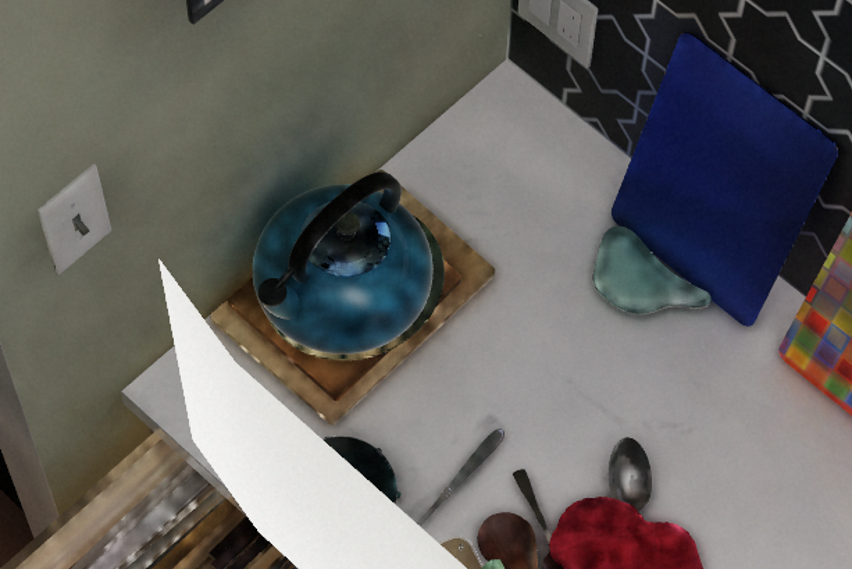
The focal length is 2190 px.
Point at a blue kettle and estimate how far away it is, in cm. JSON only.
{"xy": [330, 281], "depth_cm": 242.7}
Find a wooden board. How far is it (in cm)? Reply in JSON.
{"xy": [274, 361], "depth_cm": 253.7}
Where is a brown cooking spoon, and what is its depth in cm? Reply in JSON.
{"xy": [520, 540], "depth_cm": 244.8}
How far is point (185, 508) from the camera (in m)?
2.63
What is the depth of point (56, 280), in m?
2.23
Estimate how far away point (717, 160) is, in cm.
249.2
